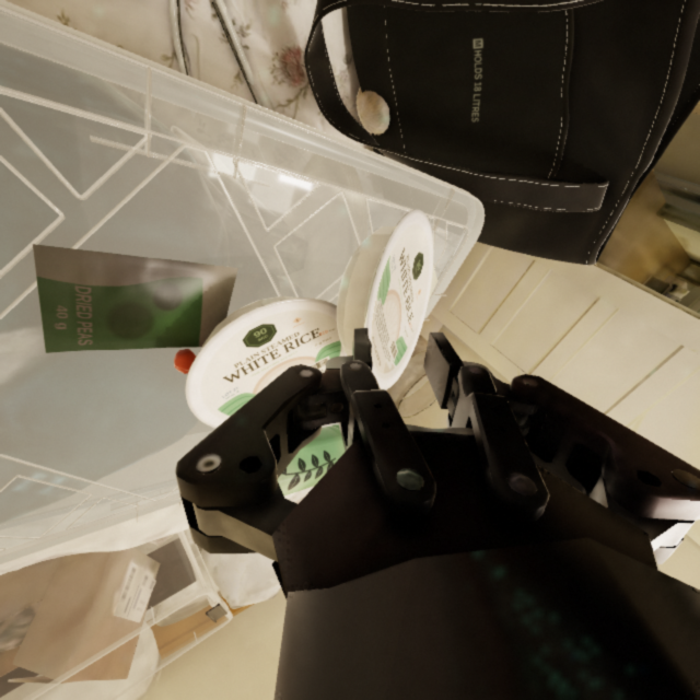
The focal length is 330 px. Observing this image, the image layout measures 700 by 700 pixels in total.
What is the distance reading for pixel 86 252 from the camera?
0.170m

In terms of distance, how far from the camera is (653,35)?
243 mm

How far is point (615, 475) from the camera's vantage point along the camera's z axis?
88mm

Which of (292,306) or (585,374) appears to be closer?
(292,306)

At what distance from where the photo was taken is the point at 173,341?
229 millimetres

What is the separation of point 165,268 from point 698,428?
192.4 cm

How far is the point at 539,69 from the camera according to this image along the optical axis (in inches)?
12.76

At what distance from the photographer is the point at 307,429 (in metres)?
0.124

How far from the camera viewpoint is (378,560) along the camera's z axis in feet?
0.208

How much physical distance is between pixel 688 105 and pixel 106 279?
0.623 m

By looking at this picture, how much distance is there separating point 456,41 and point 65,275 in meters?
0.411

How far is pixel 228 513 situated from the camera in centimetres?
7.8

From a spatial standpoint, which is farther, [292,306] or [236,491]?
[292,306]

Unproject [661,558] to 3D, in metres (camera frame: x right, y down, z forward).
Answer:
(0.084, 0.056, 0.089)

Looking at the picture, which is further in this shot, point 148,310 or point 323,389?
point 148,310

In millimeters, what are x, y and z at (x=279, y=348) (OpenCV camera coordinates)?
(-53, -1, 249)

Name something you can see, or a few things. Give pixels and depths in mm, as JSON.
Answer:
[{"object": "rice bowl", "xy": [373, 295], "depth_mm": 198}, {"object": "green packet", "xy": [78, 293], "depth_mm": 178}]

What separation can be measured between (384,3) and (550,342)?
1801mm
